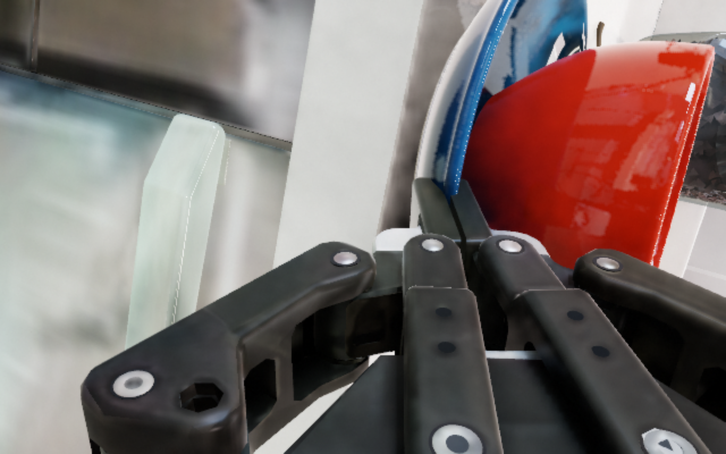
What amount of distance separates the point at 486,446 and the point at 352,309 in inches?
1.93

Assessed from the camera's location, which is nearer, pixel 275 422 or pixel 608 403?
pixel 608 403

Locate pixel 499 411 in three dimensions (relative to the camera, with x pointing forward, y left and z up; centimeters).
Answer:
(8.9, -2.0, -2.6)

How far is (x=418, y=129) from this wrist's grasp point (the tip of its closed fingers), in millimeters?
41

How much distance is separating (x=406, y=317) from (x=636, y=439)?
3.7 cm

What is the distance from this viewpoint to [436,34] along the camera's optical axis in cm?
19.4

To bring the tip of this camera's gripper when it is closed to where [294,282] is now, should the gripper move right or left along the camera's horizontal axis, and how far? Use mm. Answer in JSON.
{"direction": "left", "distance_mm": 33}

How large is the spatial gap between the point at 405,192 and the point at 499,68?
5.4cm

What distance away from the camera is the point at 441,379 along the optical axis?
0.08 m

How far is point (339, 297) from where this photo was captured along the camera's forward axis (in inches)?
4.51

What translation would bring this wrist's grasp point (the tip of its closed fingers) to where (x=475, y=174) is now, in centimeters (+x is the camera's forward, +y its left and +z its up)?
(1.9, -1.5, 1.2)

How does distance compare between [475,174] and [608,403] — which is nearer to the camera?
[608,403]

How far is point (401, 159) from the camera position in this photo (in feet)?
0.65

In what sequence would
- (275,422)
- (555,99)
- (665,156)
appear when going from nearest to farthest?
(275,422)
(665,156)
(555,99)

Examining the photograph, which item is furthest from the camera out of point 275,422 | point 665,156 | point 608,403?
point 665,156

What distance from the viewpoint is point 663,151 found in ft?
0.50

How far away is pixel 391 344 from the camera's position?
0.416 feet

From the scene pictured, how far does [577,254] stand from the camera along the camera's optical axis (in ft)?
0.55

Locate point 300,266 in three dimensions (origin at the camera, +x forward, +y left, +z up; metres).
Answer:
(0.117, 0.012, -0.007)

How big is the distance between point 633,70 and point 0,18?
27.9cm

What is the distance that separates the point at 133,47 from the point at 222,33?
0.156 feet

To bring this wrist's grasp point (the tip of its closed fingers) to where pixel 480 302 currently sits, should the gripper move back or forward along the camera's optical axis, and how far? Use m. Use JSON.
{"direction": "back", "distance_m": 0.042}

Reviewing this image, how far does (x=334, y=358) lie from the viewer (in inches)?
4.93

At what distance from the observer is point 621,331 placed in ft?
0.41

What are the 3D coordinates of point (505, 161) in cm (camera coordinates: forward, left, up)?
(17.9, -4.1, 1.9)

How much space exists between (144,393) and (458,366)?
1.71 inches

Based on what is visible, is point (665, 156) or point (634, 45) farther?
point (634, 45)
